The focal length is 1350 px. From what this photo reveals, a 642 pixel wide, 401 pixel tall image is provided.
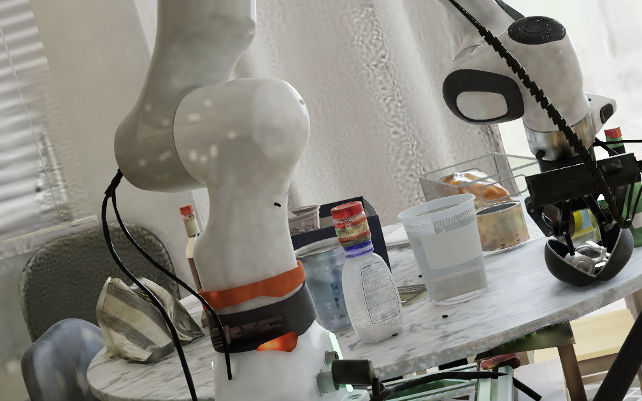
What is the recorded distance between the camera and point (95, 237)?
361.3cm

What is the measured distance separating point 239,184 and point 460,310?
559 mm

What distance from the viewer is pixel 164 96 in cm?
148.5

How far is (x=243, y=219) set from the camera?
1.45 metres

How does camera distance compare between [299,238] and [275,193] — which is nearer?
[275,193]

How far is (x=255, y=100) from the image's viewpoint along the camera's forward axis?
55.15 inches

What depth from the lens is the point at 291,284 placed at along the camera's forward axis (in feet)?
4.87

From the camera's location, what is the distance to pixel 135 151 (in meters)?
1.50

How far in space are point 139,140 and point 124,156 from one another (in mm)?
36

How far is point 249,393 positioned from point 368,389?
22.0cm

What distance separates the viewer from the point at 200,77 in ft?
4.96

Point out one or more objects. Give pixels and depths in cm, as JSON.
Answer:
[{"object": "translucent bucket", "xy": [430, 230], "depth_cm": 190.8}, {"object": "red-capped white bottle", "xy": [371, 275], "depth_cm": 182.8}]

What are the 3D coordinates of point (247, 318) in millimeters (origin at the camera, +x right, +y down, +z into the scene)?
(-80, 128, 1468)

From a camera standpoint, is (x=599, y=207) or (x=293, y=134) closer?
(x=293, y=134)

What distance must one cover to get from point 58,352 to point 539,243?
81.2cm

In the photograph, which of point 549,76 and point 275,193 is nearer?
point 275,193

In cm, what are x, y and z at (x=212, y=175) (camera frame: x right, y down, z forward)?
(-11.5, -2.6, 143.8)

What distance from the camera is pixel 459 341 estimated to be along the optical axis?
172.7cm
